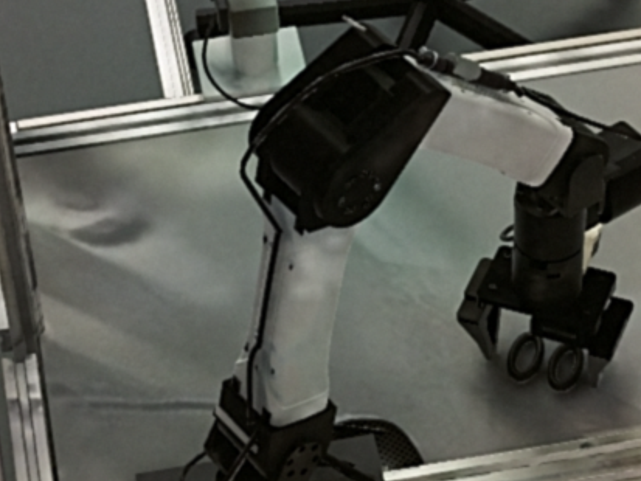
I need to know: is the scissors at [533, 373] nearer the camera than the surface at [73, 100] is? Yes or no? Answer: yes
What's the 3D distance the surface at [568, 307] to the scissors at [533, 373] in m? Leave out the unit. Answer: 0.10
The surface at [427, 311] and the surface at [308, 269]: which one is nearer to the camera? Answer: surface at [308, 269]
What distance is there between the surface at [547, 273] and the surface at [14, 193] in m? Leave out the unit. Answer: 0.44
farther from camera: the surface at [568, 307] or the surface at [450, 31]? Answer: surface at [450, 31]
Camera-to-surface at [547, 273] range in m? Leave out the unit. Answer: 2.19
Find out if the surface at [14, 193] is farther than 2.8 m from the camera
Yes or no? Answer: no
